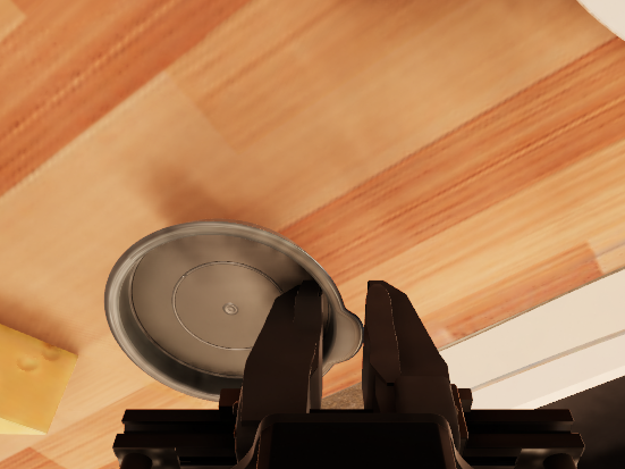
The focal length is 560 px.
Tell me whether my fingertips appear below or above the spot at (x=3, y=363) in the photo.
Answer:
above
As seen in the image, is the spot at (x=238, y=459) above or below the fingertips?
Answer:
below
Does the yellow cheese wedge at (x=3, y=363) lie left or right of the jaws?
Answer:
left
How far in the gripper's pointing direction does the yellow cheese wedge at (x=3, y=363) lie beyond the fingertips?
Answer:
0.021 m
